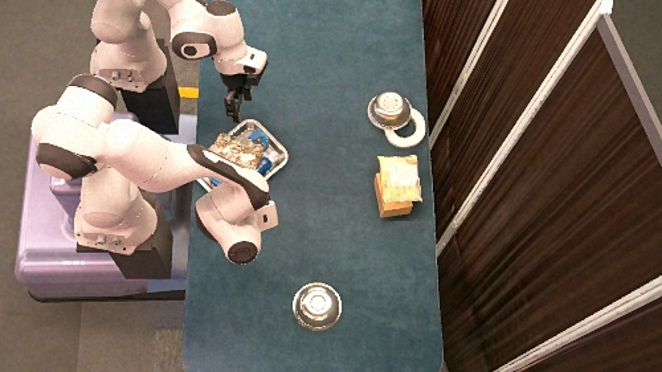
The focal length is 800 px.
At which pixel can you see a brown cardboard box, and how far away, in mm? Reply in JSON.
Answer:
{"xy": [389, 208], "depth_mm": 2220}

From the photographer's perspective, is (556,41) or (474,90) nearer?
(556,41)

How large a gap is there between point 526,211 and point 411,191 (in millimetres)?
454

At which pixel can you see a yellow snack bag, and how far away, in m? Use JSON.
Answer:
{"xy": [399, 170], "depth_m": 2.244}

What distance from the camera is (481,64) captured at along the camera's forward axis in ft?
7.170

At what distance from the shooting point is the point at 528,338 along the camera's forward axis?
6.555 feet

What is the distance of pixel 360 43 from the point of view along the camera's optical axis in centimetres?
248.0

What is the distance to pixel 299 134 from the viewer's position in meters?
2.352

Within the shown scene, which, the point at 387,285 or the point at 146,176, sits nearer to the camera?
the point at 146,176

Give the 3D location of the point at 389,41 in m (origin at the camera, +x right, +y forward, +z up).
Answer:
(0.182, 2.488, 0.445)

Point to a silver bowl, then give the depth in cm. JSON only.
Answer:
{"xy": [321, 301], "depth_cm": 212.6}

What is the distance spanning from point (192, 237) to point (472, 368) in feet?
3.167

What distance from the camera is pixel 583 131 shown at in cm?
150.0

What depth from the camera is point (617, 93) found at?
1358 mm

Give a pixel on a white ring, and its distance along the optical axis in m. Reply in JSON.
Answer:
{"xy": [400, 140], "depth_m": 2.349}

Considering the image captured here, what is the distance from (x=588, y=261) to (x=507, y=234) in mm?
383

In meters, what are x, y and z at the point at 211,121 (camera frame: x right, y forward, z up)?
(-0.351, 2.352, 0.190)

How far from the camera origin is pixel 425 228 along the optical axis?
226.7 centimetres

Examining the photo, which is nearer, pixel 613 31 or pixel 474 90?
pixel 613 31

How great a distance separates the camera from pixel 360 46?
247.5 centimetres

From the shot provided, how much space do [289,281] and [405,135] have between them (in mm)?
558
